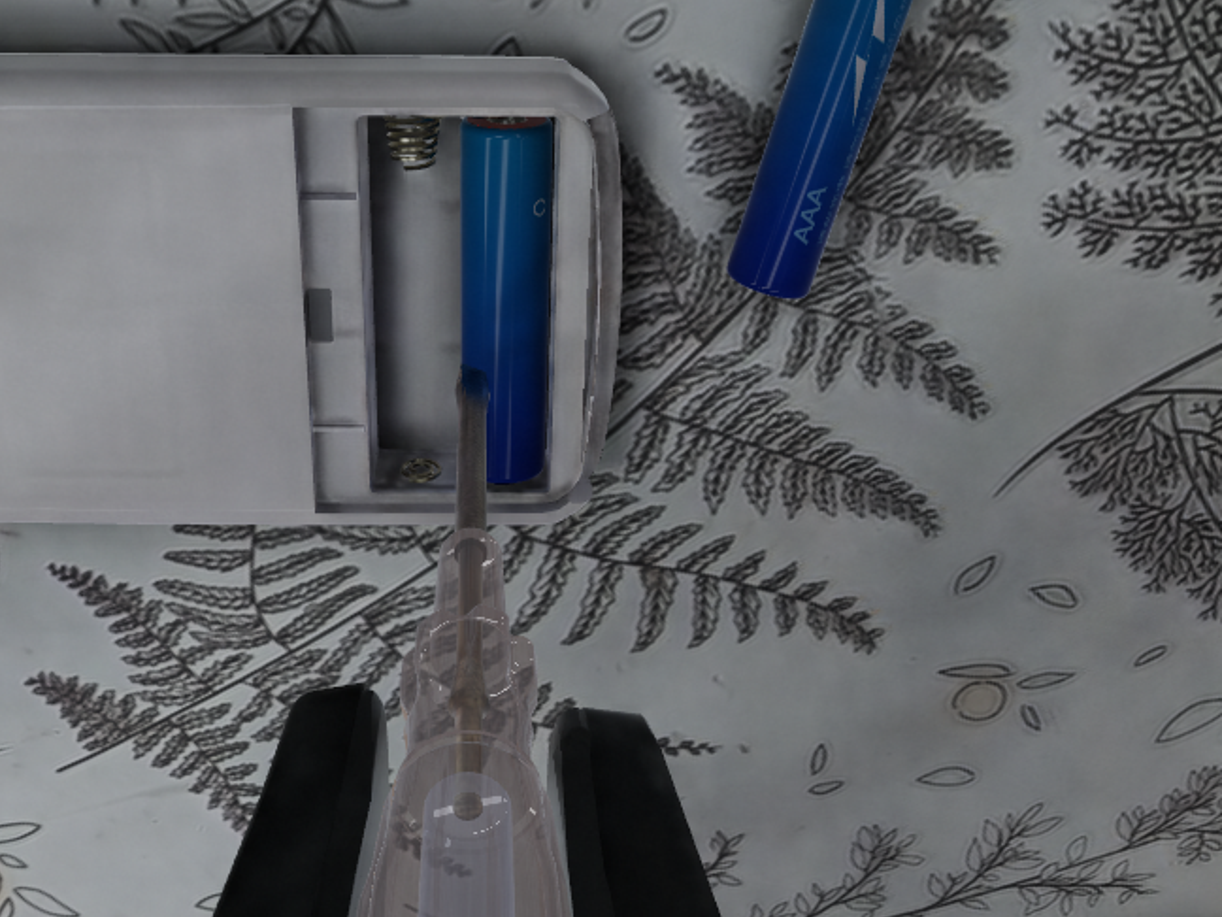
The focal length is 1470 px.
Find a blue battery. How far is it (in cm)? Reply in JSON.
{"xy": [834, 125], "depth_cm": 16.3}
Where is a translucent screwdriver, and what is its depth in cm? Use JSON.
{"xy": [483, 883], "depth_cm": 7.7}
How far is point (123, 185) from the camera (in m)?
0.157
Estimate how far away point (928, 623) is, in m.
0.206
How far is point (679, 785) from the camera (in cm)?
21.9
